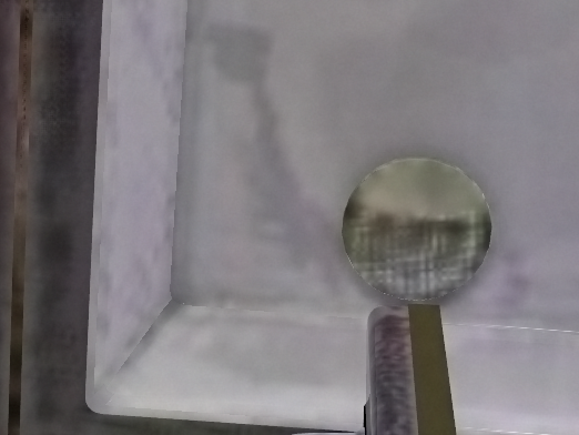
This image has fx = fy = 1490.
d(the small round disc at pixel (440, 232), pixel (361, 2)) - 3.4 centimeters
pixel (136, 92) distance to camera - 19.3 centimeters
camera depth of the small round disc at pixel (440, 232) - 20.9 centimeters
range to pixel (486, 339) - 21.2 centimeters
